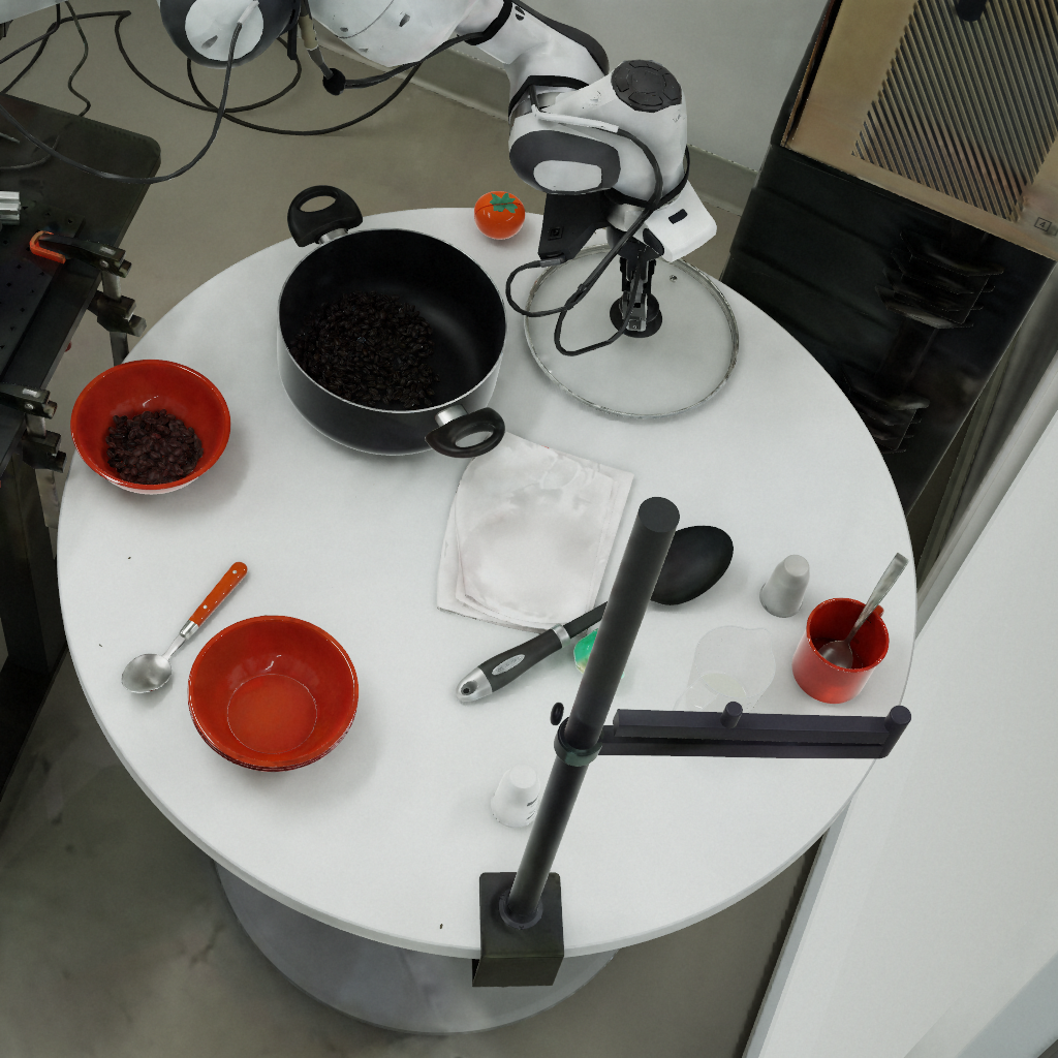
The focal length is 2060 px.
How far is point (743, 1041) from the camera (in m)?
2.687
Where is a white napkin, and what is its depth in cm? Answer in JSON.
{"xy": [504, 502], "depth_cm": 219.8}
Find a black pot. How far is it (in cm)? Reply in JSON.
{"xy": [390, 262], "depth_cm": 229.1}
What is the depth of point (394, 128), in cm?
344.4
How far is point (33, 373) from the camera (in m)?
2.106
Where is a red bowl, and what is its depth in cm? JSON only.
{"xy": [255, 690], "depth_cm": 203.3}
